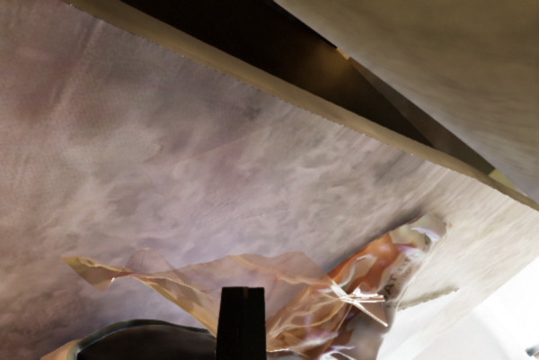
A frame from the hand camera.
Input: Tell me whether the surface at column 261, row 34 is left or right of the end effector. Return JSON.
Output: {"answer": "right"}
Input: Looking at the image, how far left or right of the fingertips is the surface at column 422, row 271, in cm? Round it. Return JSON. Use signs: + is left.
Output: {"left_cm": -15}
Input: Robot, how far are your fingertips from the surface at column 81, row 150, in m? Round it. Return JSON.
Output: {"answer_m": 0.08}
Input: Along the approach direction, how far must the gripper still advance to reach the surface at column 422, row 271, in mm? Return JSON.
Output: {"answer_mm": 242}
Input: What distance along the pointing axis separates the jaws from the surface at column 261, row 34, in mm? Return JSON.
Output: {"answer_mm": 430}
